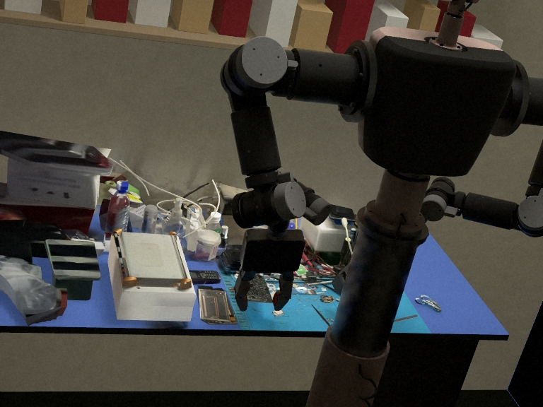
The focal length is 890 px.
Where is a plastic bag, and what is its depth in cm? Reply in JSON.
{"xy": [25, 273], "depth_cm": 222.4}
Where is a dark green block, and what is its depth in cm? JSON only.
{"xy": [77, 286], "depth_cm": 225.7}
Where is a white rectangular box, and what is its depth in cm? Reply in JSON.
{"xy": [139, 287], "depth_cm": 219.5}
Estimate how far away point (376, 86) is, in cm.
178.5
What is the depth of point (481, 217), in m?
2.099
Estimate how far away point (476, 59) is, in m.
1.767
